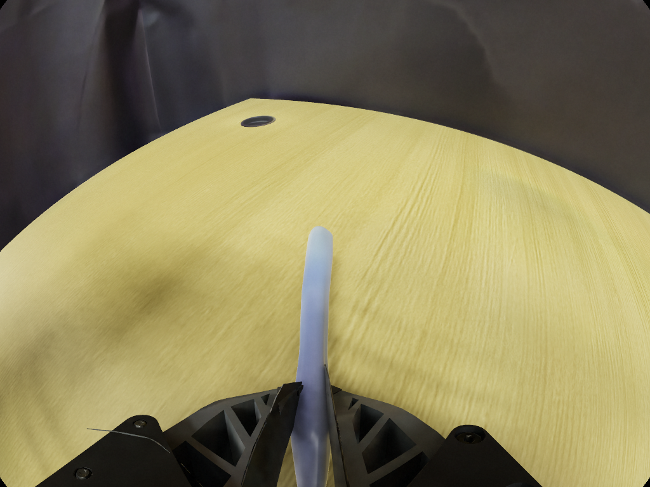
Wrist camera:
Operator: is the point at (192, 176) nearer to camera compared to the pale blue toothbrush seen at (313, 298)
1: Yes
2: No
Robot: 2
Operator: is the point at (536, 375) nearer to camera compared to the point at (527, 323)
1: No
2: Yes
Robot: 2
Operator: is the point at (18, 288) nearer to camera compared to the point at (244, 148)
1: No
2: Yes
Robot: 2
